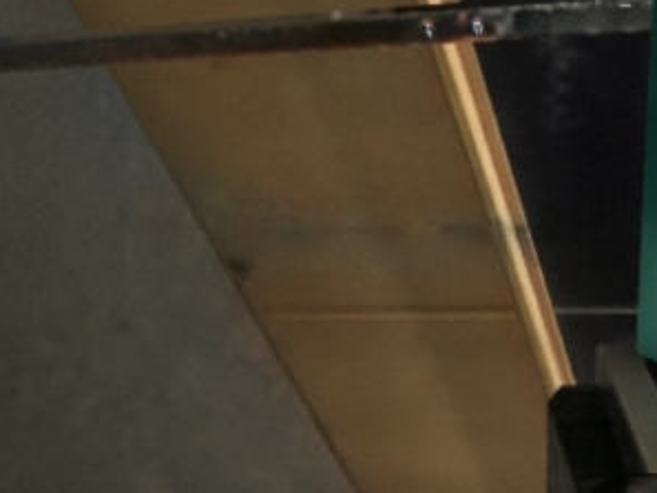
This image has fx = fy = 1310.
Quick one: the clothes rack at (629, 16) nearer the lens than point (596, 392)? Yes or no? no
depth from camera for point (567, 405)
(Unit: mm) It's roughly 153 millimeters from the lens.
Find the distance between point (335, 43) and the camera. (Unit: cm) Somewhere near 106.0 centimeters.
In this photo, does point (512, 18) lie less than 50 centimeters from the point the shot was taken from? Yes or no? no
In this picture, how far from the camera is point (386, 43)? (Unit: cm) 104.5 centimeters or so.
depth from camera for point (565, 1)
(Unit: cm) Around 98.4 centimeters.
